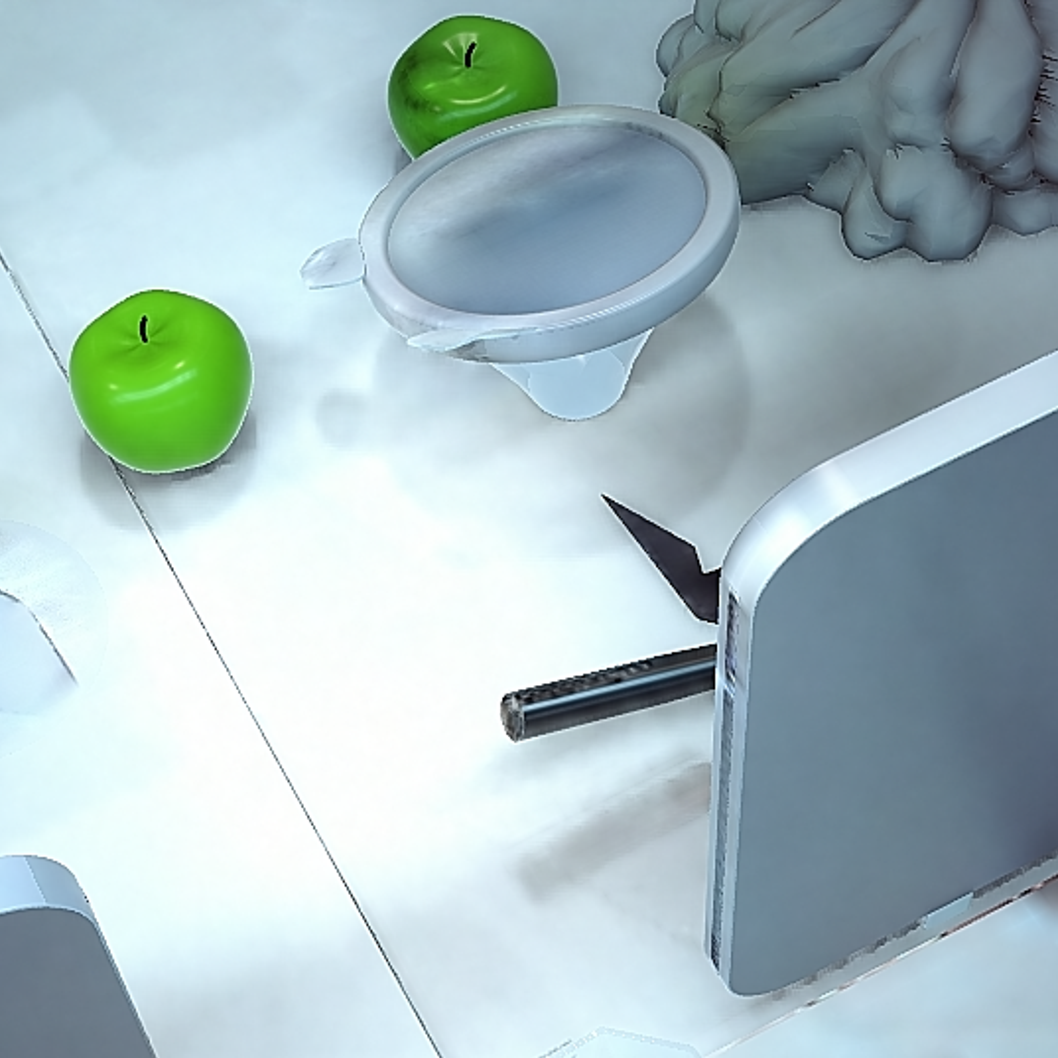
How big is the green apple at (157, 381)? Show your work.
Actual span ≈ 8.0 cm
Edge pixels: (68, 381), (253, 381)
Apparent span = 253 − 68 = 185 px
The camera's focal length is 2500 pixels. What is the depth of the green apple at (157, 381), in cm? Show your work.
Distance = focal length × actual span ÷ apparent span = 2500 × 8.0 ÷ 185 = 108.1 cm
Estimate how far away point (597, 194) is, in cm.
106.5
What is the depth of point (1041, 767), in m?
0.882
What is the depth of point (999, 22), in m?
1.117
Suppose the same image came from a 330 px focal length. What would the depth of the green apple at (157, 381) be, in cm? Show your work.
Distance = focal length × actual span ÷ apparent span = 330 × 8.0 ÷ 185 = 14.3 cm
